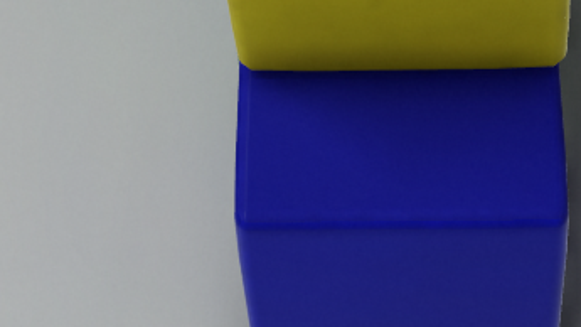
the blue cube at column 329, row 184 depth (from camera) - 11 inches
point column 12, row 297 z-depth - 13 inches
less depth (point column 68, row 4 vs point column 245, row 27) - Point column 245, row 27
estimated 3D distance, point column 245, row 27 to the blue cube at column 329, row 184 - 1 inch
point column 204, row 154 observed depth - 14 inches
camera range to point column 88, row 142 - 14 inches
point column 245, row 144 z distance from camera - 11 inches
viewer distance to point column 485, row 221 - 11 inches
